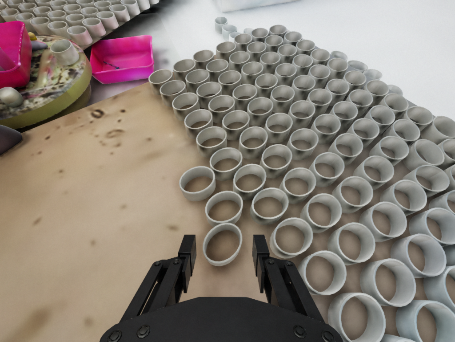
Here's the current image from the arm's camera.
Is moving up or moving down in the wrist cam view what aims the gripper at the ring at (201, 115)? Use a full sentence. In the camera picture, the vertical way to aim at the ring at (201, 115) is up.
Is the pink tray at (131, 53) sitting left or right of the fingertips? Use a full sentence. Relative to the end effector, the pink tray at (131, 53) falls on the left.
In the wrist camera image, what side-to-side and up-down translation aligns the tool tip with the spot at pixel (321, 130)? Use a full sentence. Pointing the fingers straight at the spot at pixel (321, 130) calls for a shift of 0.116 m to the right and 0.070 m up.
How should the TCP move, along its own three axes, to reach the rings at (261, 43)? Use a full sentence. The fingertips will meet the rings at (261, 43) after a gripper-frame move of 0.056 m to the right, 0.193 m up and 0.236 m forward.
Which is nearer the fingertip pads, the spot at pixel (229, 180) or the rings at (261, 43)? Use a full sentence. The hand is nearer to either the spot at pixel (229, 180) or the rings at (261, 43), and that one is the spot at pixel (229, 180).
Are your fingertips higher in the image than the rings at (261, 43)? No.
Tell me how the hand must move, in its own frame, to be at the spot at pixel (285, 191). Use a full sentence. Relative to the gripper's fingertips, the spot at pixel (285, 191) is positioned 0.055 m to the right, 0.021 m up and 0.051 m forward.
